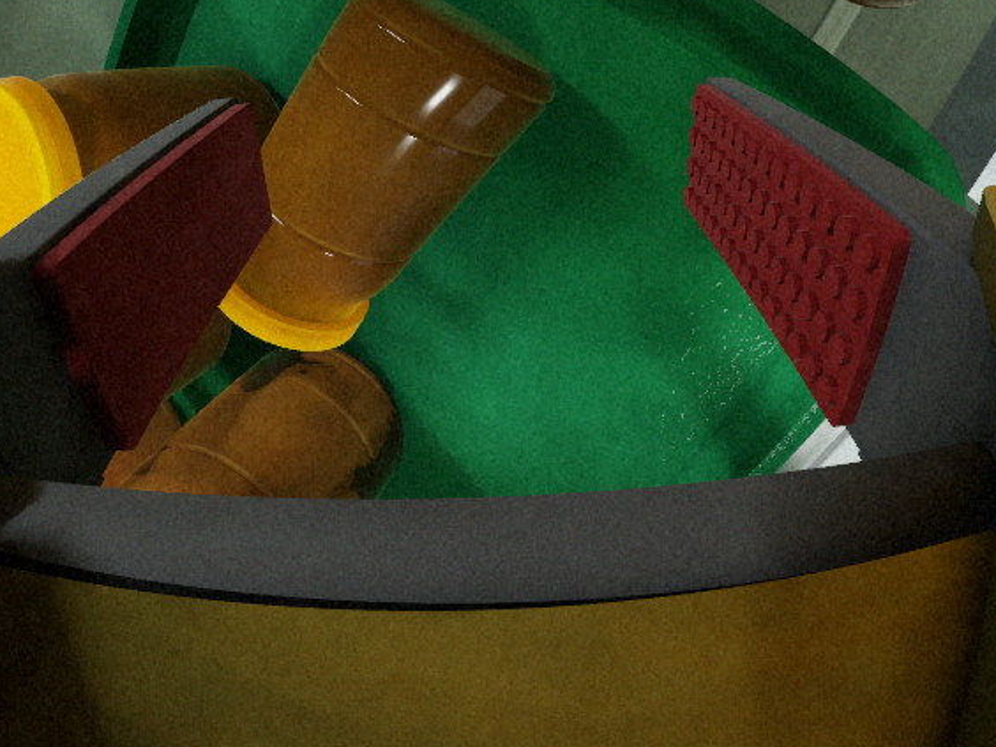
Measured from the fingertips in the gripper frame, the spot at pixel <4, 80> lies 121 millimeters left, 16 millimeters up and 33 millimeters forward.
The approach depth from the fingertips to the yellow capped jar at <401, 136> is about 53 millimeters.
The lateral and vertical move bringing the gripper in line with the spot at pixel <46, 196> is 102 millimeters left and 12 millimeters down.
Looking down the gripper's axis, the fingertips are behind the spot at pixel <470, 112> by 55 millimeters.
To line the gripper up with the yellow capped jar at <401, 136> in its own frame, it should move 19 millimeters left and 15 millimeters down.
